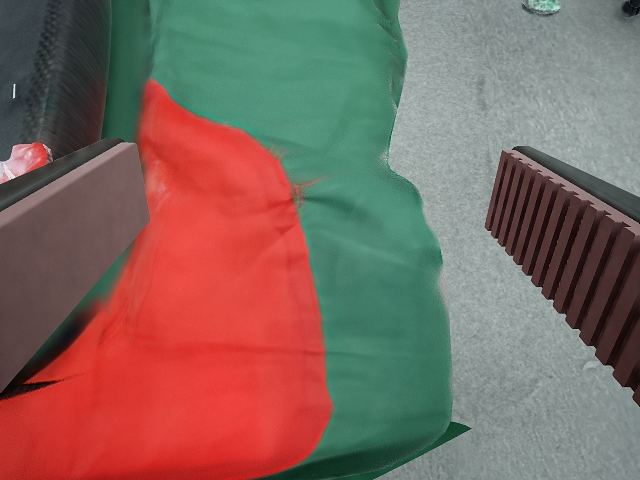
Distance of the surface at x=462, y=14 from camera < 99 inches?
yes
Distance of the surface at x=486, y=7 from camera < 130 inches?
yes
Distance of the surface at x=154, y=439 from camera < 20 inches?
yes
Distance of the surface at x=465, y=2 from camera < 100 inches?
yes
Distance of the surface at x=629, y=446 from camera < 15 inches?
no
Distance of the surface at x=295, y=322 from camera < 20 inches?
yes
